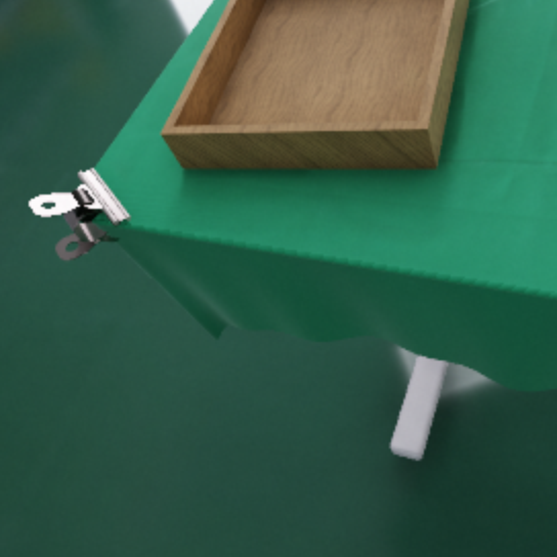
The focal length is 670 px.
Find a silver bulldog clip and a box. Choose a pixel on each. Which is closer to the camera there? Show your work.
Silver bulldog clip: pixel (91, 193), depth ≈ 52.4 cm
Box: pixel (328, 33), depth ≈ 57.9 cm
Compare the depths: 52.4 < 57.9
Closer: silver bulldog clip
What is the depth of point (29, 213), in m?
1.637
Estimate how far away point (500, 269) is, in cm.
40.1
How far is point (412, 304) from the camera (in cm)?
45.9
